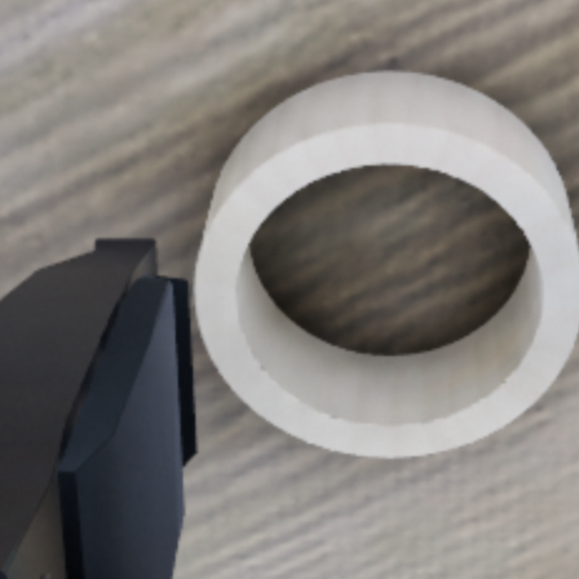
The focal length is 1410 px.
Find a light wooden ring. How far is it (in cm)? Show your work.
Pixel: (532, 327)
Edges: (195, 309), (573, 222)
Size in the image = √((573 - 195)² + (309 - 222)²) = 388 px
Physical size ≈ 4.1 cm
Depth = focal length · physical size / size in the image = 1410 · 4.1 / 388 = 14.9 cm
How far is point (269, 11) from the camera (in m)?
0.15
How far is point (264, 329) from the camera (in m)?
0.16
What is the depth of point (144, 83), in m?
0.15
